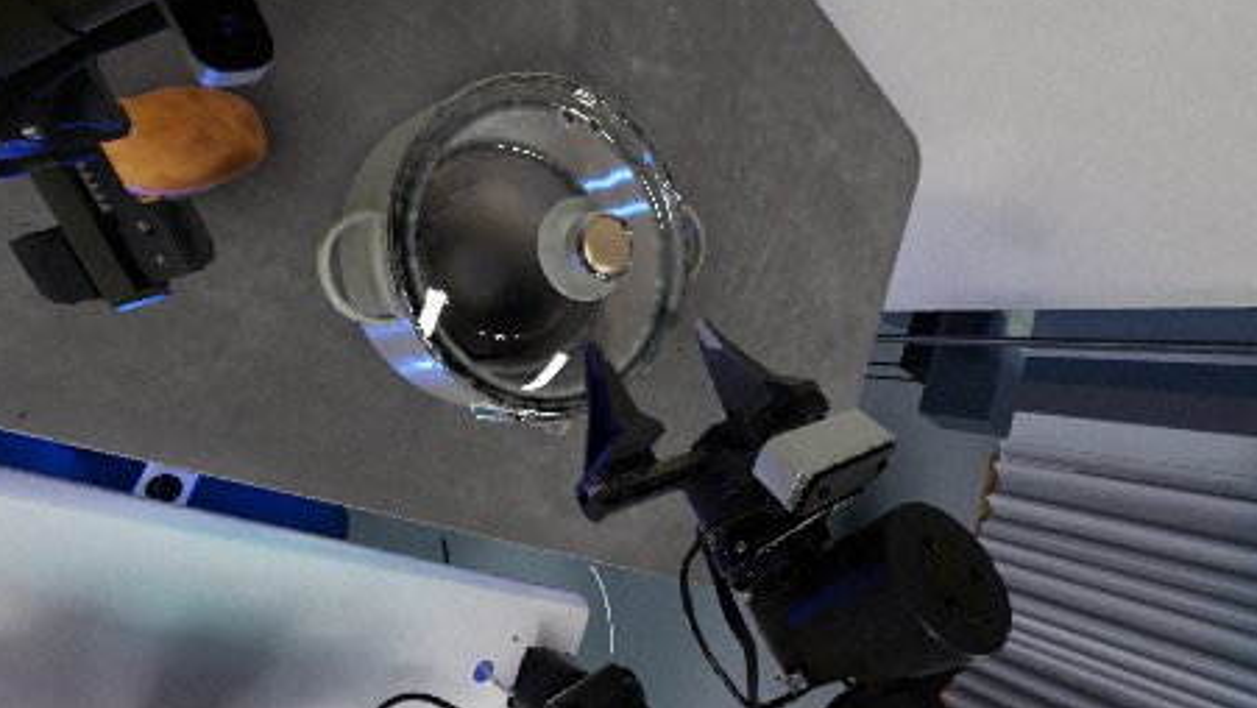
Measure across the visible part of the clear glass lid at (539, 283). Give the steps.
Actual size ≈ 23.2 cm
Endpoints: (539, 72), (539, 415)
Apparent size = 415 - 72 = 343 px
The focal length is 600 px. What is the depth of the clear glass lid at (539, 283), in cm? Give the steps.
Depth = focal length × actual size / apparent size = 600 × 23.2 / 343 = 40.6 cm
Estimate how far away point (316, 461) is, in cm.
45.5
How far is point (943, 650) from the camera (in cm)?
21.7
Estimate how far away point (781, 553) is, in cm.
28.3
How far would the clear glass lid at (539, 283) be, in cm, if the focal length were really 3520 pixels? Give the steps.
Depth = focal length × actual size / apparent size = 3520 × 23.2 / 343 = 238.1 cm
